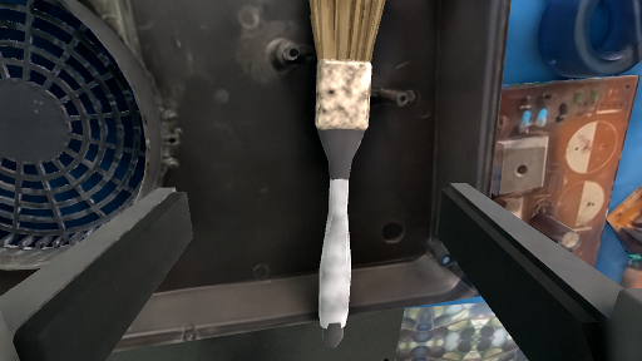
In its own frame, the gripper should go toward the point at <14, 223> by 15.1 centimetres left and 4.1 centimetres down.
The approach-axis offset between the TCP and the point at <14, 223> is 8.0 centimetres.
In its own frame, the gripper should go toward the paint brush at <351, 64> by 1.7 centimetres right and 3.5 centimetres up.
The lateral and vertical move bringing the gripper in line with the point at <359, 257> is 2.6 centimetres right and 6.9 centimetres down.
In the wrist camera image, pointing straight at the point at <405, 248> requires the gripper to move down.
The off-center distance of the point at <405, 248> from the gripper centerline is 5.3 centimetres right.
The gripper's remaining advance to be level with the paint brush is 7.7 centimetres.
